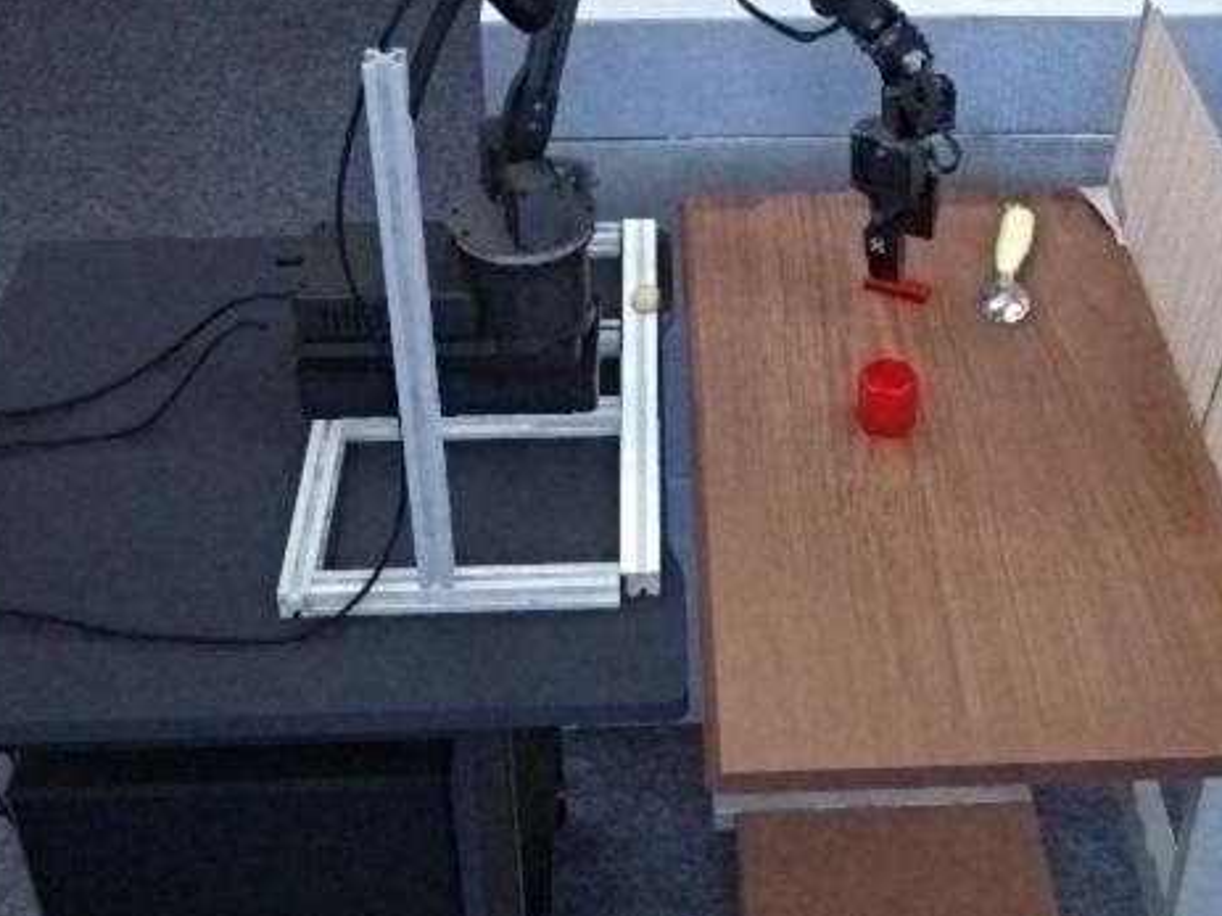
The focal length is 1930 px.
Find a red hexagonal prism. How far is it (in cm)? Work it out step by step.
Pixel: (898, 389)
Endpoints: (884, 437), (890, 359)
Size in the image = sqrt((890 - 884)^2 + (437 - 359)^2) = 78 px
Physical size ≈ 5.3 cm
Distance from the camera = focal length * physical size / size in the image = 1930 * 5.3 / 78 = 131.1 cm
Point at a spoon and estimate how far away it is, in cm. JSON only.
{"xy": [1009, 246], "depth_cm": 147.1}
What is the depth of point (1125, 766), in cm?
107.5
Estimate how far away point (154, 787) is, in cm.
130.9
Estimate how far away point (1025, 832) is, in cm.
187.9
